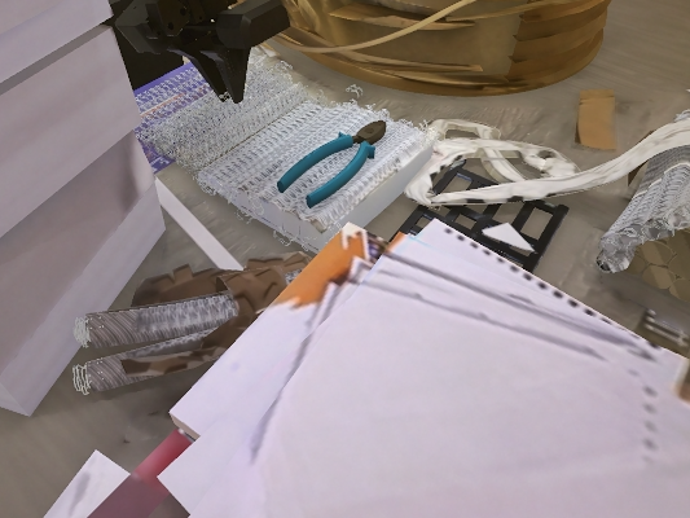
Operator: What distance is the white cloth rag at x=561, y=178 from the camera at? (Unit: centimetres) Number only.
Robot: 55.6
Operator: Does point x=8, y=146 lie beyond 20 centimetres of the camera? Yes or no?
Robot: yes
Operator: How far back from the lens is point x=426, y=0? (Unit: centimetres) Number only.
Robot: 64.1
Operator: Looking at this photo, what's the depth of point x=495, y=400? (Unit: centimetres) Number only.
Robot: 23.8
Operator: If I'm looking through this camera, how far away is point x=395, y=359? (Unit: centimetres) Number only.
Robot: 24.9
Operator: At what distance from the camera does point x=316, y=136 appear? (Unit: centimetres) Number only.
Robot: 56.1
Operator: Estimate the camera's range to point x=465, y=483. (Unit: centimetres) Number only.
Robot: 21.4
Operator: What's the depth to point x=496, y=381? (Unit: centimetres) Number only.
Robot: 24.5
